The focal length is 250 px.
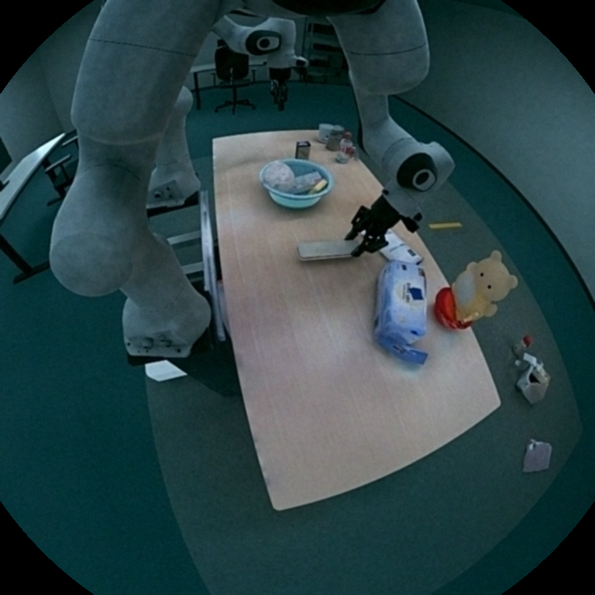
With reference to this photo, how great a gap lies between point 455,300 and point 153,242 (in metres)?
0.617

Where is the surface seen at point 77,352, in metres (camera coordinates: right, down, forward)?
(-1.408, 0.350, 1.124)

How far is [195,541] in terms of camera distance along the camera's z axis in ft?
2.359

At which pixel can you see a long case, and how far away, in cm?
(305, 249), 61.3 cm

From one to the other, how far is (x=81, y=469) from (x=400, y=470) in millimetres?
1775

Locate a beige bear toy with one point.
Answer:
[479,287]

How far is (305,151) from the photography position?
0.828 meters

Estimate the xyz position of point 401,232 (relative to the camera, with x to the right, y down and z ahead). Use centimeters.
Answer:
(33.8, -21.3, 73.9)

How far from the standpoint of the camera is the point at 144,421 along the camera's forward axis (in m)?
1.011

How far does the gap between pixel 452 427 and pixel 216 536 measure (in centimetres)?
117.7

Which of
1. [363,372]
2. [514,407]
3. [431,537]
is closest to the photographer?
[363,372]

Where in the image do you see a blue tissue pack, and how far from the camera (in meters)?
(407,304), 0.510 meters

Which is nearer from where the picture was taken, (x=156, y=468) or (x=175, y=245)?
(x=175, y=245)

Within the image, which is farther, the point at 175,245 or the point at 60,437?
the point at 60,437

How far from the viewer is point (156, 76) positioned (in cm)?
11.7

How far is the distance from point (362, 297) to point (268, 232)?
0.319 metres

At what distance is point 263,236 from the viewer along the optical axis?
2.224 feet

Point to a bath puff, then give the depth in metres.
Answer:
(278,177), 0.666 metres

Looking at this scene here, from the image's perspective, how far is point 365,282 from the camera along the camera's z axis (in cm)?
62.7

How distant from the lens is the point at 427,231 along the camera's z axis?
6.100ft

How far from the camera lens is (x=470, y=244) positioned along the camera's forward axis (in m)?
1.859
